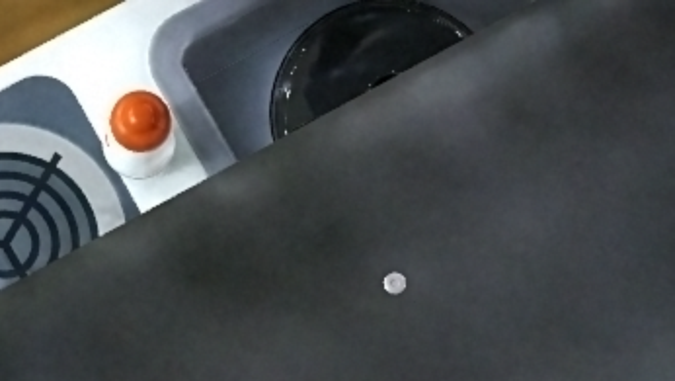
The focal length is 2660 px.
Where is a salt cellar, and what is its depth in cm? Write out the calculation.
Position in the image: (145, 116)
Endpoints: (103, 134), (173, 134)
Apparent span = 173 − 103 = 70 px
Physical span ≈ 3.4 cm
Distance = focal length × physical span ÷ apparent span = 2660 × 3.4 ÷ 70 = 129.2 cm
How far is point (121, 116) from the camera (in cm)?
123.1
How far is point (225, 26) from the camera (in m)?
1.300
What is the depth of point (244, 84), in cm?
136.6
